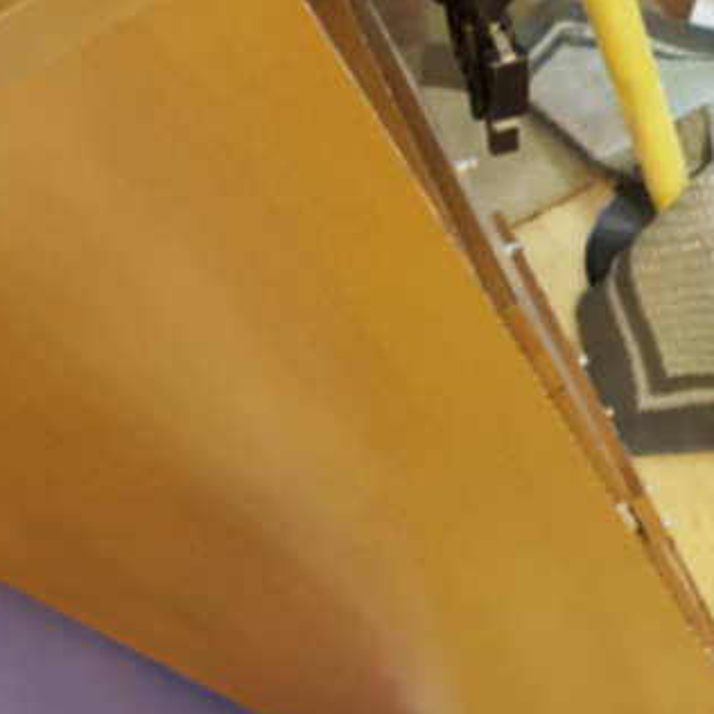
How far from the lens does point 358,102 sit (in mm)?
601

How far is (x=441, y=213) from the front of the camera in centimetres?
84.3

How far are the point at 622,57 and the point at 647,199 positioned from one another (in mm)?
492

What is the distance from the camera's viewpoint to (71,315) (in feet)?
2.186

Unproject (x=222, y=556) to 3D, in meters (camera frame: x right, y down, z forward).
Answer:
(-0.101, 0.147, 0.936)

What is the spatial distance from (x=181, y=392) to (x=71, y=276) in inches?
5.36

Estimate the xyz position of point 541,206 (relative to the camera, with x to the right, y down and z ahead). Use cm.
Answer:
(32.8, -27.0, 214.3)

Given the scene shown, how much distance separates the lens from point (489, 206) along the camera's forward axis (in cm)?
218.6

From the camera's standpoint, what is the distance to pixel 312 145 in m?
0.616

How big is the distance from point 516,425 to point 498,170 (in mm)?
1369

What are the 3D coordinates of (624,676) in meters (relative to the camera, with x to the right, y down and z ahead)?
(0.303, 0.356, 1.441)

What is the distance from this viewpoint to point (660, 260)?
72.10 inches

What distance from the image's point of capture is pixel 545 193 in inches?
84.71

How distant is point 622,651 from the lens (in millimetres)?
1372

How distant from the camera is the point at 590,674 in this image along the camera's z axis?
1400mm
